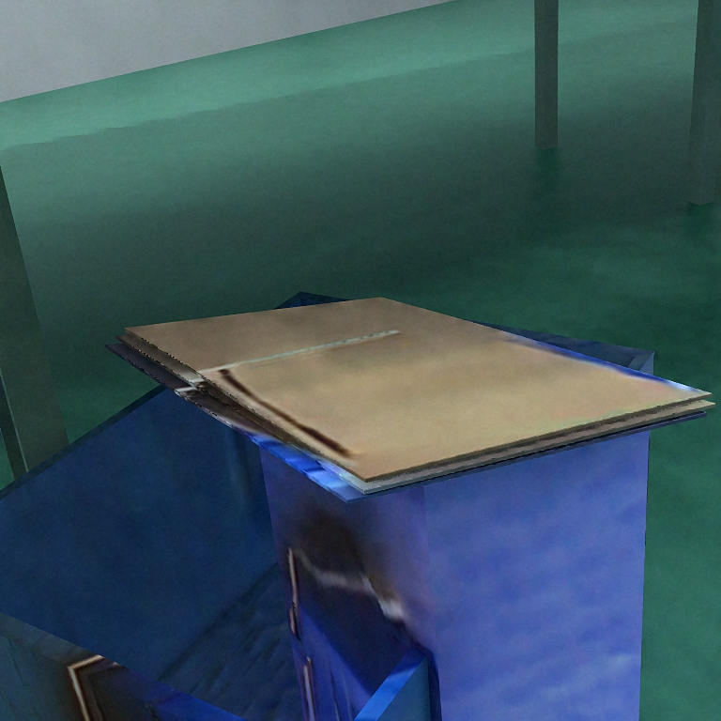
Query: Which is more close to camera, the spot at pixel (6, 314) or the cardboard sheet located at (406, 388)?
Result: the cardboard sheet located at (406, 388)
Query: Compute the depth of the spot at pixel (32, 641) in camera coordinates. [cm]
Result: 67 centimetres
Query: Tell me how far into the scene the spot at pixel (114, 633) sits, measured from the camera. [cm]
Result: 97 centimetres
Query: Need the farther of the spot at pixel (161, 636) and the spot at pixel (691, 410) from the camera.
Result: the spot at pixel (161, 636)
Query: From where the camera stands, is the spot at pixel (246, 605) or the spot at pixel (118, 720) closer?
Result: the spot at pixel (118, 720)
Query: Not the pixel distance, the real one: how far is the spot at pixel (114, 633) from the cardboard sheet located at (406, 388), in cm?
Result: 52 centimetres
